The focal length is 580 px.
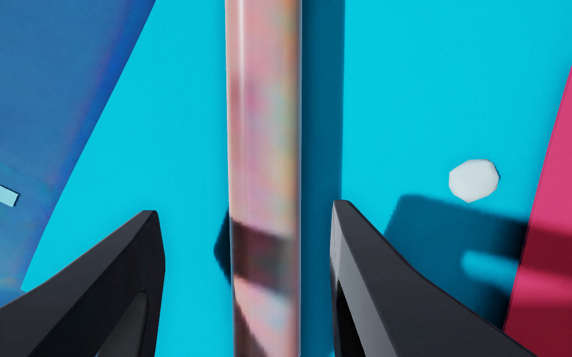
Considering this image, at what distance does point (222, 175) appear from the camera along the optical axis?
124 mm

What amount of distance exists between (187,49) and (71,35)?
25 millimetres

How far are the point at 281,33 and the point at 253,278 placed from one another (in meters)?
0.047

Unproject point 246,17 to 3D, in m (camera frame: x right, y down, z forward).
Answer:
(-0.007, -0.029, 0.103)

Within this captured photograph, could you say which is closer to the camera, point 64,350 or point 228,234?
point 64,350

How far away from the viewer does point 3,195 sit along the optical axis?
0.127 m

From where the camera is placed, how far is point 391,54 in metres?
0.119

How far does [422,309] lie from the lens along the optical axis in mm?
62

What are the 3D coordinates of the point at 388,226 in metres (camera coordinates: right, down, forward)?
(0.023, 0.011, 0.127)

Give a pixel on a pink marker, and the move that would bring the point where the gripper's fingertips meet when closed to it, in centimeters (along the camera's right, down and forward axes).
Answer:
[263, 266], offset (0.3, 0.7, 0.4)

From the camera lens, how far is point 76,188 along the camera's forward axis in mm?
125

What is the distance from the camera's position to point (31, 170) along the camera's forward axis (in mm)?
127

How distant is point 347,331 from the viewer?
94 millimetres

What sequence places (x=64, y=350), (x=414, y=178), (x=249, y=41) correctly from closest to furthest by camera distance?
(x=64, y=350) < (x=249, y=41) < (x=414, y=178)

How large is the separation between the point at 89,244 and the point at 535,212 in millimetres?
97

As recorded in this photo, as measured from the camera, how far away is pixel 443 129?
0.402 feet

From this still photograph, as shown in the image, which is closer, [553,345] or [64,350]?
[64,350]
